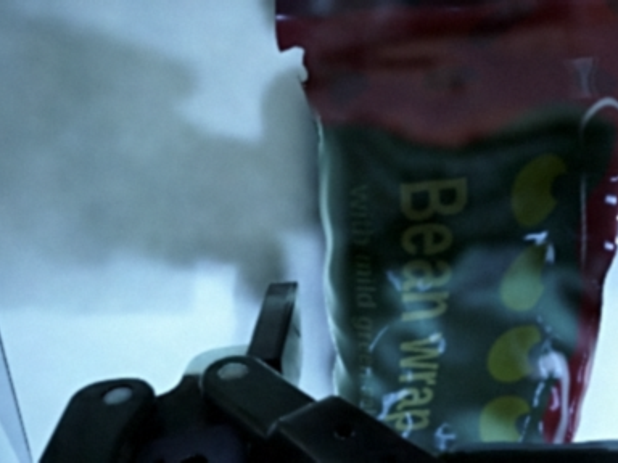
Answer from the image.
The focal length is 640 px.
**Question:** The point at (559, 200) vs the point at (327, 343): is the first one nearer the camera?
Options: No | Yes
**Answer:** Yes

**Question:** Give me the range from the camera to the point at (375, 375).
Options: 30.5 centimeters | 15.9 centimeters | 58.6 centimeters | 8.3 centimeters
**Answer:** 15.9 centimeters

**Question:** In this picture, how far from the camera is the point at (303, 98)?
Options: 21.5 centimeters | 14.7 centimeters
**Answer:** 14.7 centimeters

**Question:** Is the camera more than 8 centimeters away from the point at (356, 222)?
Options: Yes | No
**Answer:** Yes

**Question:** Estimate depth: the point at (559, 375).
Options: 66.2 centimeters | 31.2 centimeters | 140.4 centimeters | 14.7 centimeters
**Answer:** 14.7 centimeters

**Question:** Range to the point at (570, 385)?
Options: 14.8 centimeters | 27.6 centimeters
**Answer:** 14.8 centimeters

